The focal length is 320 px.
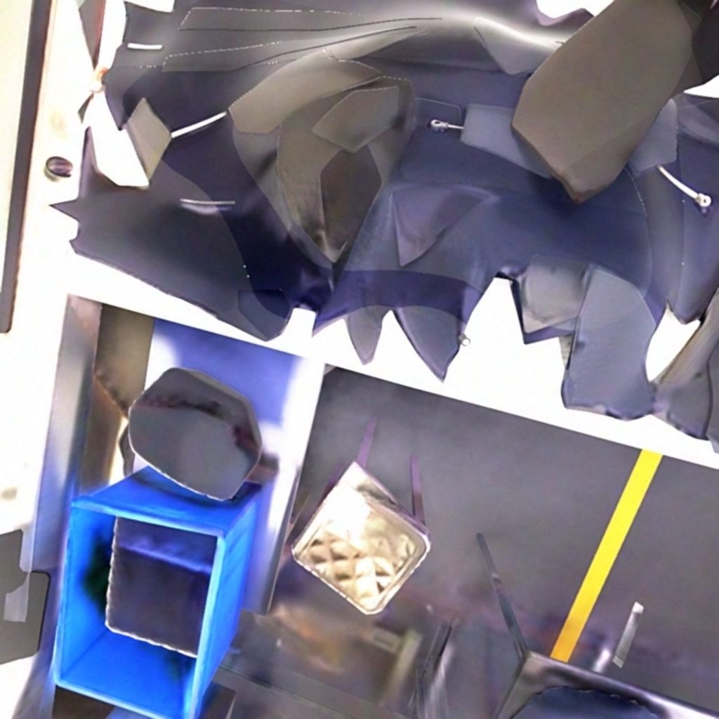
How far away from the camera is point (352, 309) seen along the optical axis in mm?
471

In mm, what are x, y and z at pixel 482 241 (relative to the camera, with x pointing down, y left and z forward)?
(-139, -144, 371)

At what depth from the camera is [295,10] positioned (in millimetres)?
437

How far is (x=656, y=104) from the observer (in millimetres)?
247

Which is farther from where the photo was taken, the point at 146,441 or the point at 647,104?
the point at 146,441

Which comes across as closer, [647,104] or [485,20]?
[647,104]

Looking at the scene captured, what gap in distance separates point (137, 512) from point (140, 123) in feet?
2.48

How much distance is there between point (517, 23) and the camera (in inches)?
16.12

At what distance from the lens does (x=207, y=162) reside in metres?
0.46

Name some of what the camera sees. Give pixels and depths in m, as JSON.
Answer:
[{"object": "long black bar", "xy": [37, 78], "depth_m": 0.583}]

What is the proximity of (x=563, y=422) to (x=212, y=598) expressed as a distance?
808 mm

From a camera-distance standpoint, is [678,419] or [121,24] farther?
[121,24]

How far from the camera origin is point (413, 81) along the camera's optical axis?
0.36 metres

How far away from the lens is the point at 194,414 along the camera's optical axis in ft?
2.42

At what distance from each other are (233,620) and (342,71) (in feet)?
4.18

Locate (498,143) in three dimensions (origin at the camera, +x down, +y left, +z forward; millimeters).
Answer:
(-244, -157, 357)

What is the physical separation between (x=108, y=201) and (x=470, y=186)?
1.849ft

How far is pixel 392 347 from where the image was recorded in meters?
0.50
